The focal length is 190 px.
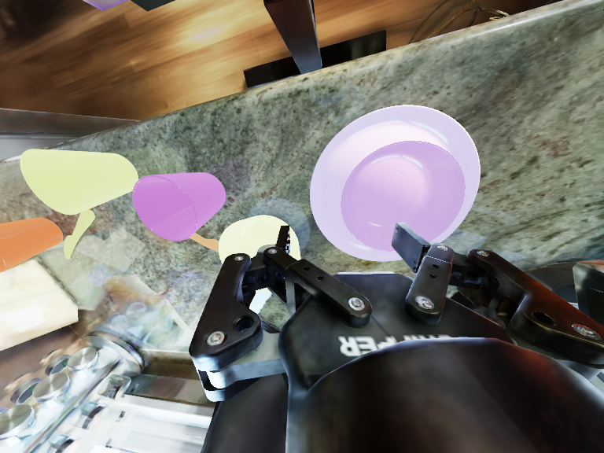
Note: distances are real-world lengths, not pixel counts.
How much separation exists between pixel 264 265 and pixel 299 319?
44 millimetres

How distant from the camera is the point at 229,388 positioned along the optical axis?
0.067 m

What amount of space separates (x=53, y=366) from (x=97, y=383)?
129 mm

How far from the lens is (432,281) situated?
3.19 inches

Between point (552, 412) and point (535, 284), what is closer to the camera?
point (552, 412)

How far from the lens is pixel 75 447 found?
1.339ft

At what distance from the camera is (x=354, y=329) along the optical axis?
6.8 centimetres

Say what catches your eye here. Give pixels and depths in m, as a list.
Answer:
- yellow knife (80, 227): 0.354 m
- yellow cup (71, 171): 0.212 m
- purple cup (171, 205): 0.257 m
- purple bowl (432, 182): 0.221 m
- orange cup (34, 237): 0.337 m

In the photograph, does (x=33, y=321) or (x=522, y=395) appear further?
(x=33, y=321)

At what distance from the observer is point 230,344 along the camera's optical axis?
0.062 m

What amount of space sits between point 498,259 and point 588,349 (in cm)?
4.7

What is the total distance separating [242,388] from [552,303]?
0.406 ft

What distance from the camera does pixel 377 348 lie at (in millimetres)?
62

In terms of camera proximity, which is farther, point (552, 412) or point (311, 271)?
point (311, 271)

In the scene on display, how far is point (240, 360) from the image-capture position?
6.5 cm

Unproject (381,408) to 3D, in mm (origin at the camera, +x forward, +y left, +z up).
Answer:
(32, -13, -31)

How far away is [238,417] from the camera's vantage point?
331 mm

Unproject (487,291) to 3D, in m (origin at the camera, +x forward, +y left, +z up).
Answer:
(0.105, -0.103, -0.036)
